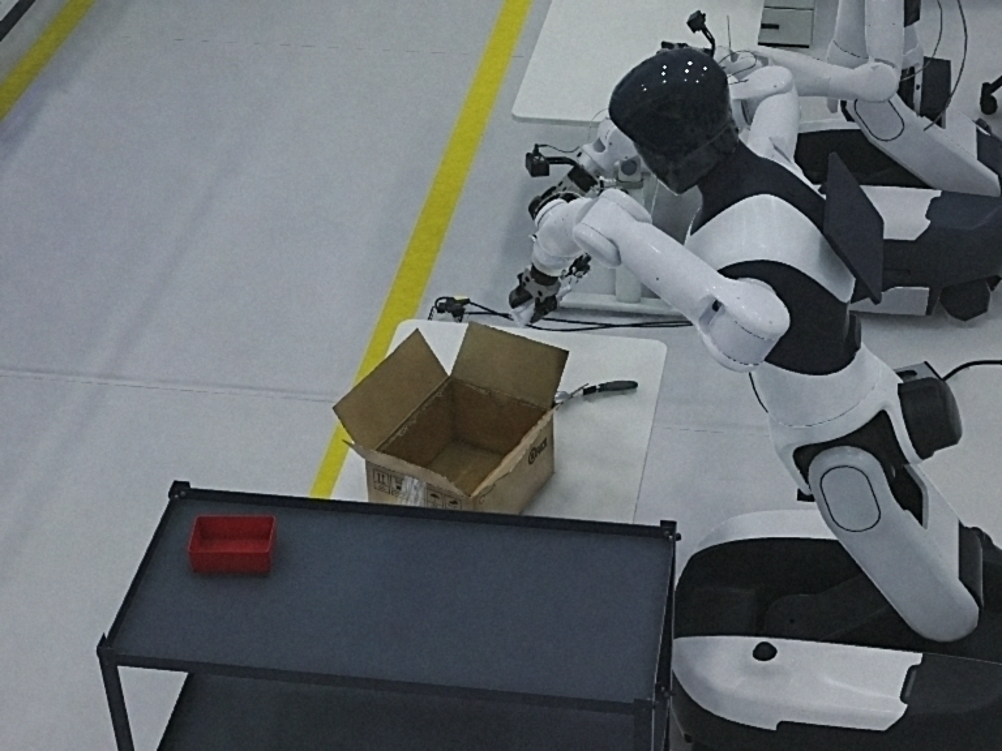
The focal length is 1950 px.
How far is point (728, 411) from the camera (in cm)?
503.1
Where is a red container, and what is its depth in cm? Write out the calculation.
Location: (227, 533)
Edges: (189, 544), (275, 544)
Size in the image = 275 − 189 = 86 px
Physical size ≈ 13.2 cm
Distance = focal length × physical size / size in the image = 1950 × 13.2 / 86 = 299.3 cm
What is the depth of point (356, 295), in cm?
552.0
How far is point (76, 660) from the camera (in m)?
4.36
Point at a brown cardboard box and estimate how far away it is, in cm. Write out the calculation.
Location: (508, 434)
Edges: (335, 404), (553, 422)
Size in the image = √((553 − 335)² + (422 − 404)²) = 219 px
Physical size ≈ 41.0 cm
Distance = focal length × physical size / size in the image = 1950 × 41.0 / 219 = 365.1 cm
